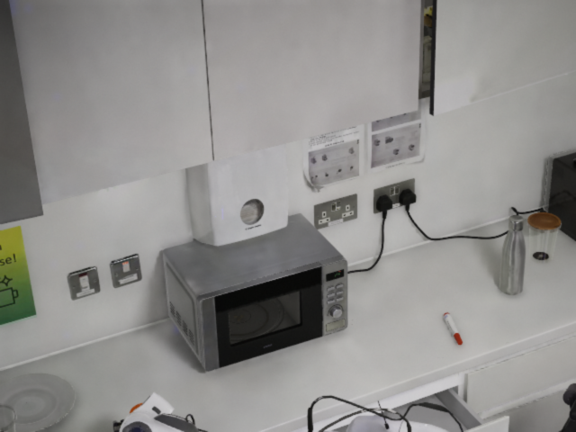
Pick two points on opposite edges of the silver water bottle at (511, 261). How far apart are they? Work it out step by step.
Actual size ~ 7.0 cm
Opposite edges: (501, 261), (525, 263)
Apparent size = sqrt((525 - 501)**2 + (263 - 261)**2) = 24 px
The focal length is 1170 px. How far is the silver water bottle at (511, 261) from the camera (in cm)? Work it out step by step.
Depth = focal length * actual size / apparent size = 1170 * 7.0 / 24 = 341.2 cm
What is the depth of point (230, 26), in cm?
277.2
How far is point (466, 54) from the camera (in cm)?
306.2
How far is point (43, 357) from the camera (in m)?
3.301
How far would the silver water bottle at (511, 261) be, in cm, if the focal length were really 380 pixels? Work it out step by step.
Depth = focal length * actual size / apparent size = 380 * 7.0 / 24 = 110.8 cm
